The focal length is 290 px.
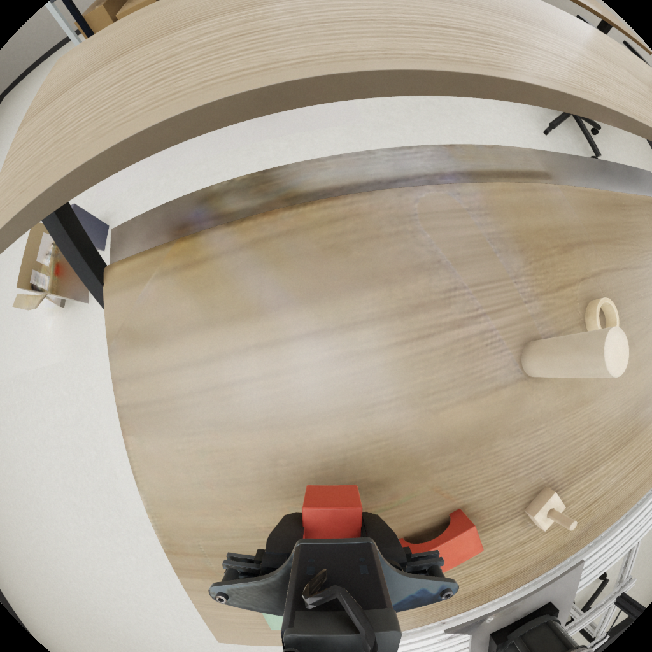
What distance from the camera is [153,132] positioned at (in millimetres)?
84

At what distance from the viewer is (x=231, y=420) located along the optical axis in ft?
0.652

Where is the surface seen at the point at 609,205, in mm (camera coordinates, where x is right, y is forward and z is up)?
(341, 215, 145)

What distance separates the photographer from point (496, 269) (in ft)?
0.681

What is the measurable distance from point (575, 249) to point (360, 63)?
0.266 metres

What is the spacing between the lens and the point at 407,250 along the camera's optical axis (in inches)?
8.28

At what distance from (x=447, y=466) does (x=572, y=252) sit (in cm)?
23.1

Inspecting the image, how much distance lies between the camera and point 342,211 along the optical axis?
0.705 ft

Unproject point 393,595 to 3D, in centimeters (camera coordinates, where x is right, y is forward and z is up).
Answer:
(2.6, 7.8, -10.5)

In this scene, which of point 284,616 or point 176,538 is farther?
point 176,538

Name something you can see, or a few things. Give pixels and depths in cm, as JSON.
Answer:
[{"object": "light wooden ring", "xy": [613, 319], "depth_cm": 18.9}, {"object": "wooden cylinder", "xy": [607, 361], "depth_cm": 10.9}]

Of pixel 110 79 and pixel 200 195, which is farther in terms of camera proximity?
pixel 200 195

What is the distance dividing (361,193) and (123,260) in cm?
21.3

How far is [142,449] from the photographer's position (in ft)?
0.645

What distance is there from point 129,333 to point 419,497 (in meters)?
0.266

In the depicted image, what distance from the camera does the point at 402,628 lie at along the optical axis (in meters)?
0.171

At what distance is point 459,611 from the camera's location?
0.171 meters

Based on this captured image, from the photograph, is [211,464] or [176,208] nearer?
[211,464]
